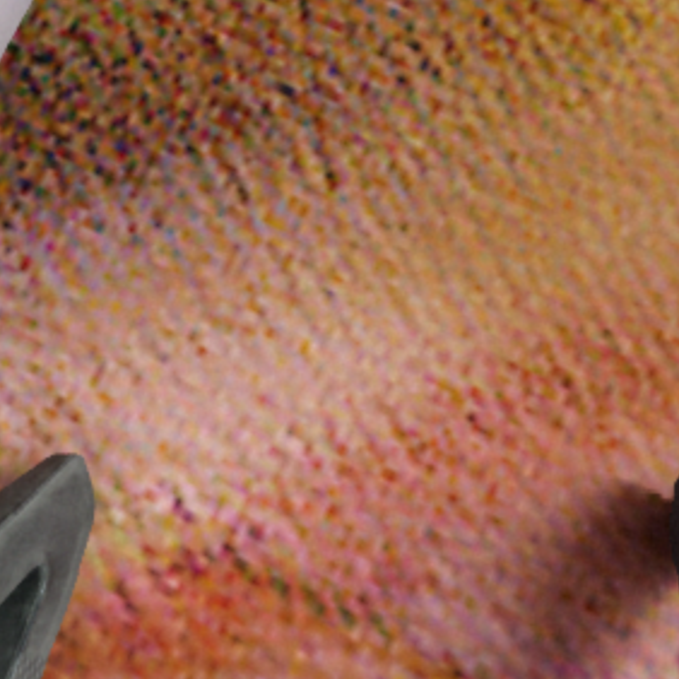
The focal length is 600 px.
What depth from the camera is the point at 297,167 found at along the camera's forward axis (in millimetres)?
100

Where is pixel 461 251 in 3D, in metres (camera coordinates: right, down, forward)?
(0.021, -0.017, 0.100)

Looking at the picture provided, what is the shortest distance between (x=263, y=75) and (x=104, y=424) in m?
0.07

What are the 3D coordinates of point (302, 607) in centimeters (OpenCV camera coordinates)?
(-0.6, 3.9, 11.2)

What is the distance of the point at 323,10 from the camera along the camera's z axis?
95 millimetres

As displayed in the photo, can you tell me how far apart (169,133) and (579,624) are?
105mm

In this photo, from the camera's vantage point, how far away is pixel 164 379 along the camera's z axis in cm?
10.8

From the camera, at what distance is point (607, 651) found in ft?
0.36

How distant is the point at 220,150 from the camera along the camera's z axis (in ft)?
0.33

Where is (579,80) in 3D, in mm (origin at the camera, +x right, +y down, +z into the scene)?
(42, -46, 94)

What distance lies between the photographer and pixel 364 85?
9.7 centimetres

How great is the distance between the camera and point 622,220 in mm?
97

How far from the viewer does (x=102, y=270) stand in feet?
0.35

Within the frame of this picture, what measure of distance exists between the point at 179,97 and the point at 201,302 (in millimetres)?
36

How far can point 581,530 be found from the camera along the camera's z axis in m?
0.11

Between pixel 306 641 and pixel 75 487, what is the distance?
44 millimetres

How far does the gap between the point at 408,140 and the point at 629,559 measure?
76 mm
